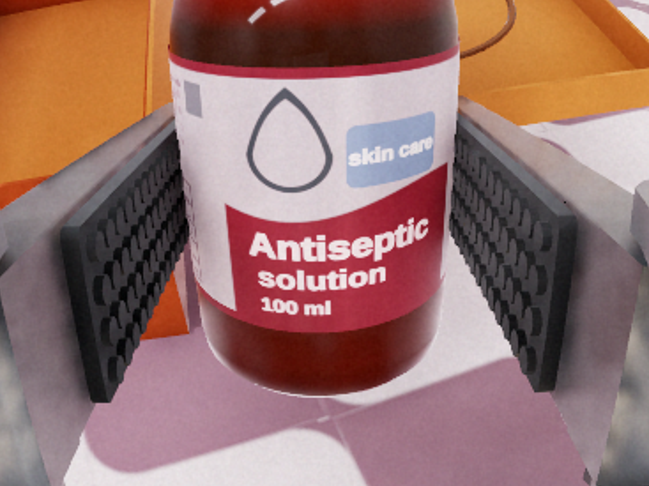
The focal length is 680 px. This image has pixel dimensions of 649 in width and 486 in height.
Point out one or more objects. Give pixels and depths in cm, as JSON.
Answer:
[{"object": "small red bottle", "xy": [370, 82], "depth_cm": 8.7}]

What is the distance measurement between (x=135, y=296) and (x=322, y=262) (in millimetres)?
30

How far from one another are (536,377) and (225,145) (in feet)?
0.172

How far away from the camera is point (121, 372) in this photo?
7.1 cm

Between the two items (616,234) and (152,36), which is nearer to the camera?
(616,234)

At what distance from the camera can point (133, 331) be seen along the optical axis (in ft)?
0.251

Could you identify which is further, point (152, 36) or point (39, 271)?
point (152, 36)

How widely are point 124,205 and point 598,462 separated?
0.186 ft

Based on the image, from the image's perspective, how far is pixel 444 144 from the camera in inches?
3.99

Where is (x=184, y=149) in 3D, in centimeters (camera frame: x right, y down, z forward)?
(-2.2, -1.5, 10.3)

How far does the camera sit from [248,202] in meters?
0.096

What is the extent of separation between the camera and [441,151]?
101 mm

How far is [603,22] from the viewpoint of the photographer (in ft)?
0.614

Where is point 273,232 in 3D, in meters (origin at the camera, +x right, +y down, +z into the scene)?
(-0.007, -0.002, 0.097)

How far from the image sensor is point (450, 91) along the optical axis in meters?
0.098

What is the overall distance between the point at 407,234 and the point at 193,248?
36 mm

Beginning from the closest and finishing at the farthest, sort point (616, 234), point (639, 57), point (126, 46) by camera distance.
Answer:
point (616, 234) → point (639, 57) → point (126, 46)

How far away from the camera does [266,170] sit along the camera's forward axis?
0.093 m
